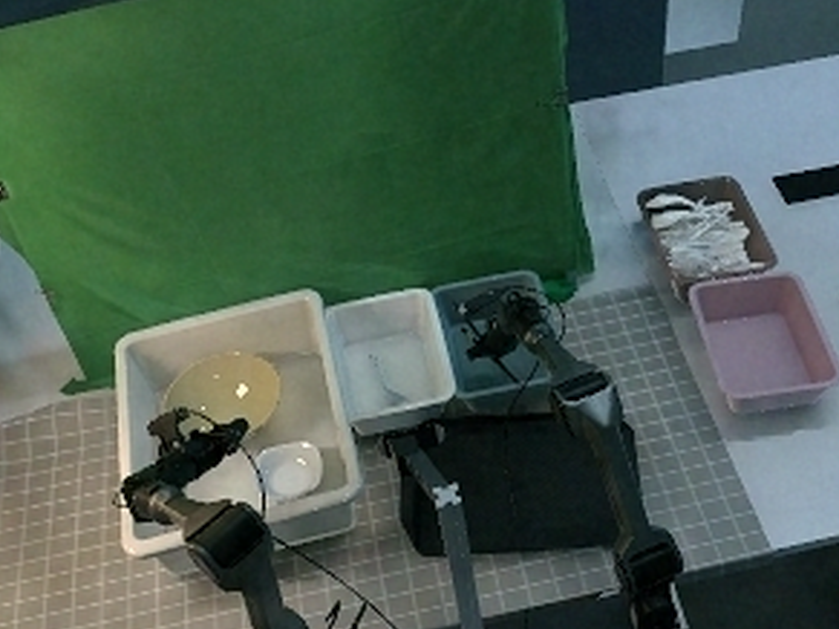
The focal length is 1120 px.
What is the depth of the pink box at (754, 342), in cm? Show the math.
True size ≈ 23.8 cm
Edge pixels: (709, 358), (821, 320)
Apparent size = √((821 - 709)² + (358 - 320)²) = 118 px
Distance = focal length · true size / apparent size = 1120 · 23.8 / 118 = 225.9 cm
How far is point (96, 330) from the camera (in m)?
2.162
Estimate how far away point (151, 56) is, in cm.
179.8
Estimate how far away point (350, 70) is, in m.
1.908
